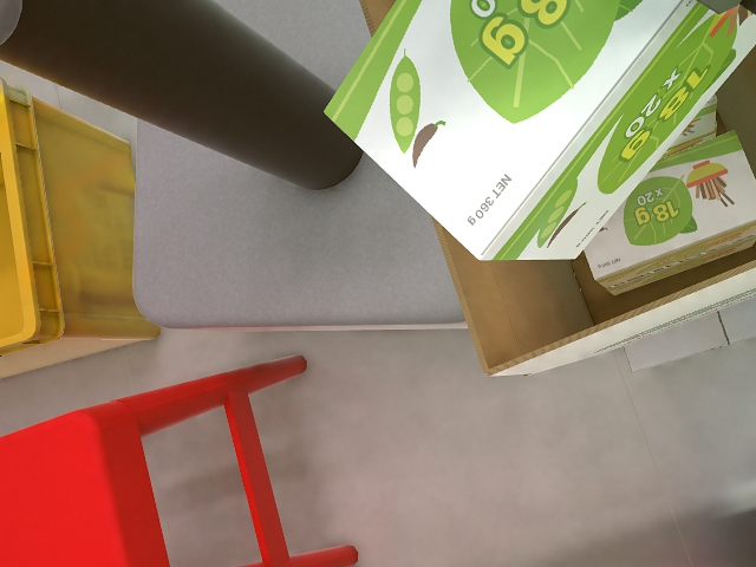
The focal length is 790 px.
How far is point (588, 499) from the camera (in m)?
1.150
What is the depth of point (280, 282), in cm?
102.6
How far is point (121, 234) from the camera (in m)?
1.336
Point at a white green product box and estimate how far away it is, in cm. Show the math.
Position in the image: (705, 259)
Edges: (609, 292), (755, 239)
Size in the image = √((755 − 609)² + (292 − 239)²) = 155 px
Real size ≈ 13.8 cm
Depth = focal length × real size ÷ size in the image = 790 × 13.8 ÷ 155 = 70.3 cm
